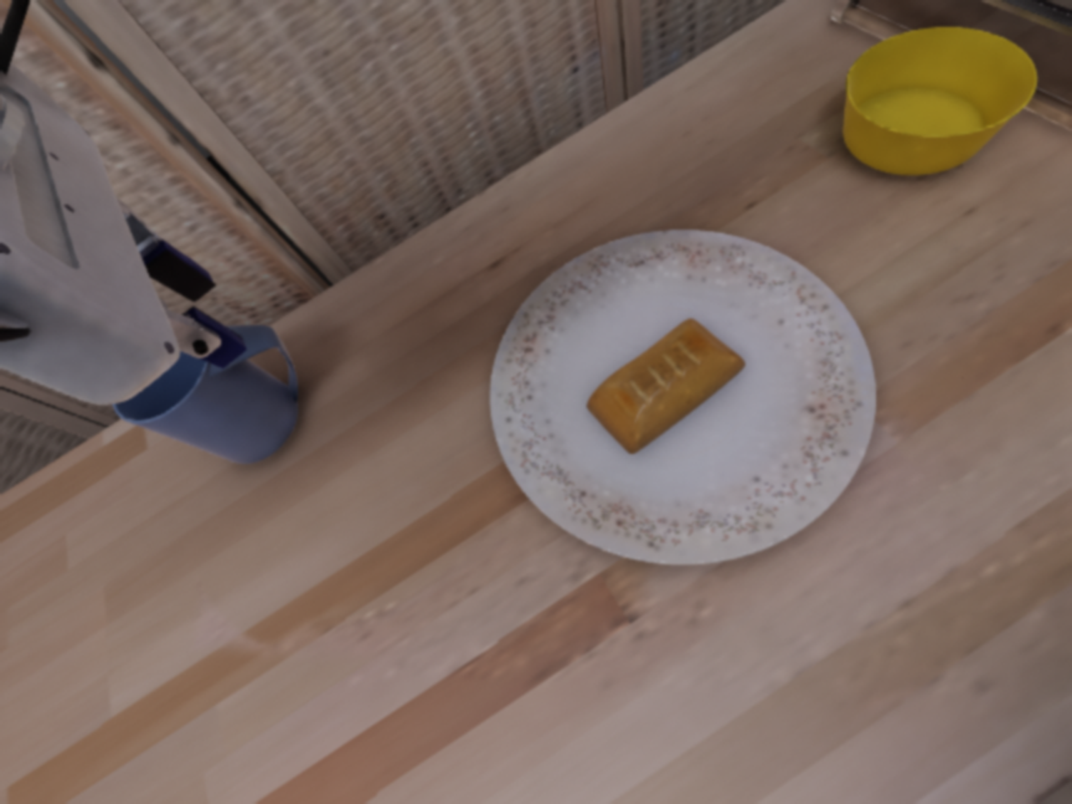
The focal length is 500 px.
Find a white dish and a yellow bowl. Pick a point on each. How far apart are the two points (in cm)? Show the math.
White dish: pixel (602, 298), depth: about 39.8 cm
Yellow bowl: pixel (922, 126), depth: about 40.1 cm
Difference across the image: about 29.2 cm
Depth difference = 40.1 - 39.8 = 0.3 cm
Distance = sqrt(difference across the image^2 + depth difference^2) = sqrt(29.2^2 + 0.3^2) = 29.2 cm
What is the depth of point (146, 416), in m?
0.37
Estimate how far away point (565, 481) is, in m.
0.34
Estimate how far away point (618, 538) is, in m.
0.31
